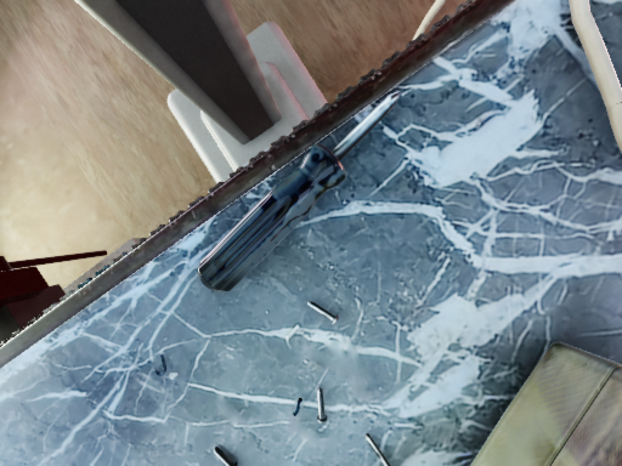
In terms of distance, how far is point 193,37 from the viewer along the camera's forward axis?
0.382 m

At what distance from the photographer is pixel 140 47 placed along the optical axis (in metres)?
0.356

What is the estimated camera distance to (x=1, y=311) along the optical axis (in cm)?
37.4

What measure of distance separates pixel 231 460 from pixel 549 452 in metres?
0.141

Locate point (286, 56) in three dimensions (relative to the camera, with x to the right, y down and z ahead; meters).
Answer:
(-0.085, -0.605, 0.813)

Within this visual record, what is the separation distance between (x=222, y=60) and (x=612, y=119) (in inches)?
21.13

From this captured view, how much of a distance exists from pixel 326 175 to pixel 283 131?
0.761 meters

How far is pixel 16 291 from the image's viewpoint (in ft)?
1.209

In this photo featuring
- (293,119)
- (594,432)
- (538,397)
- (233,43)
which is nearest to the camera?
(594,432)

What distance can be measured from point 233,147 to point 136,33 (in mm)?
465

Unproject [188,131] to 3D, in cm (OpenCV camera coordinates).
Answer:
(-44.0, -36.6, 85.7)

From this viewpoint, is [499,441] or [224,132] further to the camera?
[224,132]

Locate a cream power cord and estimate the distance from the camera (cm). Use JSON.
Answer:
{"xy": [582, 21], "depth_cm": 10.0}

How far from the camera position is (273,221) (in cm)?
10.0

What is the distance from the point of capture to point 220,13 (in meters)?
0.377

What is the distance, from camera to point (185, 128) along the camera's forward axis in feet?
2.825

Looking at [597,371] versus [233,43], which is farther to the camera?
[233,43]

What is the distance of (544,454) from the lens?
0.086 meters
